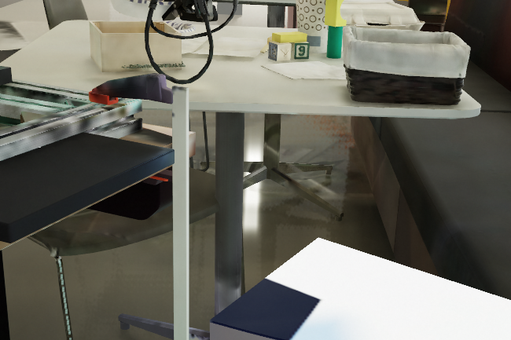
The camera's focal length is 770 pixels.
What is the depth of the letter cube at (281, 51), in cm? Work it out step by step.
Actual size: about 4.3 cm
Opposite edges: (268, 50), (290, 52)
Apparent size = sqrt((290 - 268)^2 + (52 - 50)^2) = 22 px
Distance = focal length * actual size / apparent size = 770 * 4.3 / 22 = 150.5 cm
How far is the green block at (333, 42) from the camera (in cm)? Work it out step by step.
Actual size: about 5.9 cm
Opposite edges: (333, 58), (335, 26)
Apparent size = sqrt((335 - 333)^2 + (58 - 26)^2) = 32 px
Distance = focal length * actual size / apparent size = 770 * 5.9 / 32 = 142.0 cm
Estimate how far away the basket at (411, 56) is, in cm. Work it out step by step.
Actual size: about 17.8 cm
Opposite edges: (344, 63), (466, 70)
Apparent size = sqrt((466 - 344)^2 + (70 - 63)^2) = 122 px
Distance = focal length * actual size / apparent size = 770 * 17.8 / 122 = 112.3 cm
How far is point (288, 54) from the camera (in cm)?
142.9
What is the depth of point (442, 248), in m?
1.424
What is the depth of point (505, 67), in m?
2.630
